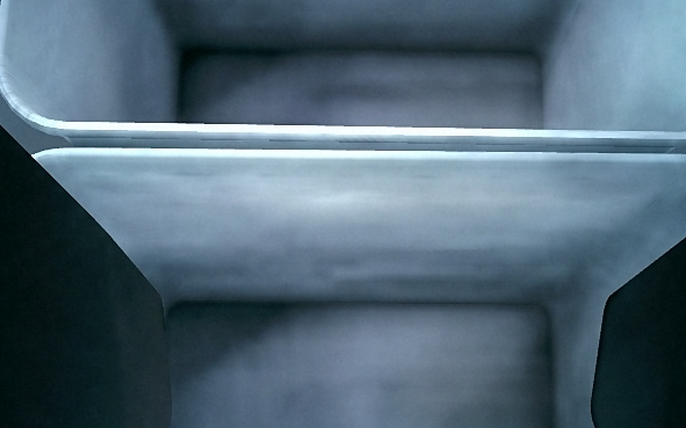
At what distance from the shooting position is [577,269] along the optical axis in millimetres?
156

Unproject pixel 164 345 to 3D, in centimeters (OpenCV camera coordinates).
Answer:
(-1.5, 1.1, 7.2)

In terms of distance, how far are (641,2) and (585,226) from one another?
0.125 feet

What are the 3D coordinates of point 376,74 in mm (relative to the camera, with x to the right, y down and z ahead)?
(8, -32, 203)

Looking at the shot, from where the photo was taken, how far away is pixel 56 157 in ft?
0.34

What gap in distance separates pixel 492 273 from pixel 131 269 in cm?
10.8

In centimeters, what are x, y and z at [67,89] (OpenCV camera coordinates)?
(-3.9, -1.8, 12.7)

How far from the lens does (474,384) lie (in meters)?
0.19

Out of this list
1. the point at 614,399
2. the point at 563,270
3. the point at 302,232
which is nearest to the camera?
the point at 614,399

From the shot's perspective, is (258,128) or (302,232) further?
(302,232)

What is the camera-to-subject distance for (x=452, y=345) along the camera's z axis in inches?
7.44

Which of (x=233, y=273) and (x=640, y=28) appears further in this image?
(x=233, y=273)

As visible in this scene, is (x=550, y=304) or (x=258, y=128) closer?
(x=258, y=128)

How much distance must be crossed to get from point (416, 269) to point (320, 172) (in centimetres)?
5.6

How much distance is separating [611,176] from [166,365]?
60 millimetres

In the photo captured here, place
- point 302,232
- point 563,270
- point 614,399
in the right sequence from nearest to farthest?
point 614,399 → point 302,232 → point 563,270

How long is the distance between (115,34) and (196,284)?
0.05 m

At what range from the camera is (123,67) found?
156 millimetres

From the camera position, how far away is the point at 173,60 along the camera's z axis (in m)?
0.20

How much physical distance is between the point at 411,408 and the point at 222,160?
0.10m

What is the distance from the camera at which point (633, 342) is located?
0.213ft

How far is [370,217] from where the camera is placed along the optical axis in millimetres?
125

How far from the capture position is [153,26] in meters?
0.18
